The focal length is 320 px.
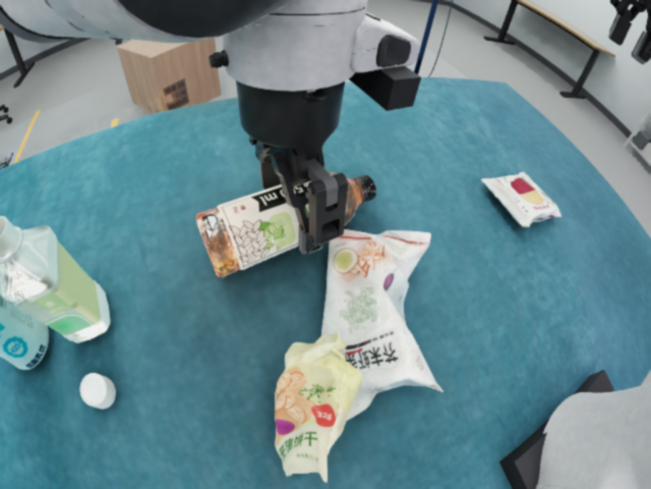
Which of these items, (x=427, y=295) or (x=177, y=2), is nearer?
(x=177, y=2)

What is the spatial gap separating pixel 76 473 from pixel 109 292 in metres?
0.196

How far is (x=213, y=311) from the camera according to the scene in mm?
298

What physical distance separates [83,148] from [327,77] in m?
0.480

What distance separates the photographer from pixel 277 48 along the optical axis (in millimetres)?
144

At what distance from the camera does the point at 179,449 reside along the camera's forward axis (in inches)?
8.71

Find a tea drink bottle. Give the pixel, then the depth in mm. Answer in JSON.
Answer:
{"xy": [262, 212], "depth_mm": 288}

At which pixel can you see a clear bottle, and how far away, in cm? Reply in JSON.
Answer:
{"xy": [81, 303], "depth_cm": 22.3}

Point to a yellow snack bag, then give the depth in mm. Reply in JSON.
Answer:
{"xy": [313, 420], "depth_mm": 186}

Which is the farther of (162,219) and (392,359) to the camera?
(162,219)

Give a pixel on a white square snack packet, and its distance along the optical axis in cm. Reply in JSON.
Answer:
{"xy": [534, 207], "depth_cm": 37.9}

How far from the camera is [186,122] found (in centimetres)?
45.9

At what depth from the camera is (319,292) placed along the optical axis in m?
0.320

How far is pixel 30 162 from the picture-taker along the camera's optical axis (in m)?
0.395

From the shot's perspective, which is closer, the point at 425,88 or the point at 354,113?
the point at 354,113

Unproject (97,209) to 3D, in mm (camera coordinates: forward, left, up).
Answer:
(352, 302, 46)

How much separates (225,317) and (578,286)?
0.451 metres

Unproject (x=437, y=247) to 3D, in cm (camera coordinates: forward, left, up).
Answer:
(36.5, -13.2, -0.3)

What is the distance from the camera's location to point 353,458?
234mm

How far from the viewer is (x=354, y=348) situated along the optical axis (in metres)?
0.248

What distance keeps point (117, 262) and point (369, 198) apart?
0.971 ft
